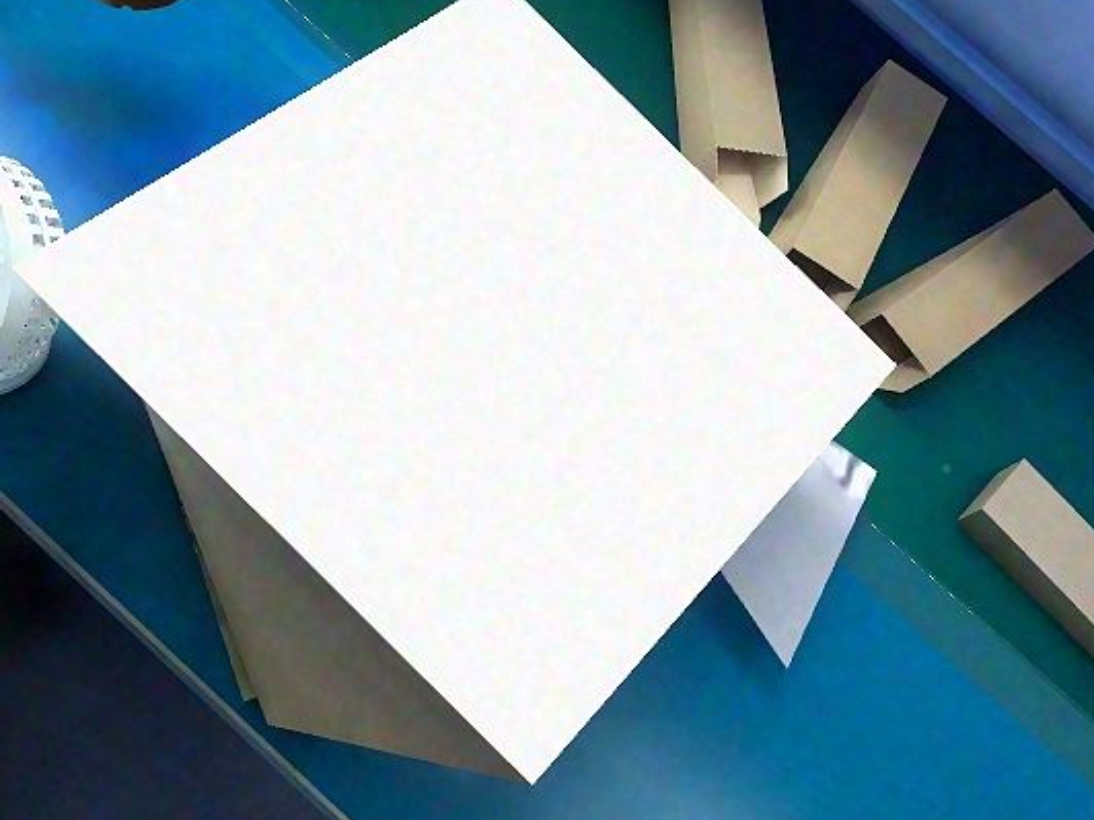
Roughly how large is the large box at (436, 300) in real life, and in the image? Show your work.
True size ~ 35.3 cm
Endpoints: (256, 121), (714, 575)
Size in pixels = sqrt((714 - 256)**2 + (575 - 121)**2) = 645 px
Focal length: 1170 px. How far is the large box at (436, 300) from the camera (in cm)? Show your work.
Distance from the camera = focal length * true size / size in pixels = 1170 * 35.3 / 645 = 64.0 cm
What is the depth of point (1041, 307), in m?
1.10
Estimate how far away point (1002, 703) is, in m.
0.90
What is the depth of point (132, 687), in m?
1.45
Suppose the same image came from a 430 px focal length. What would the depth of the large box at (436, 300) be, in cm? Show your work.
Distance from the camera = focal length * true size / size in pixels = 430 * 35.3 / 645 = 23.5 cm
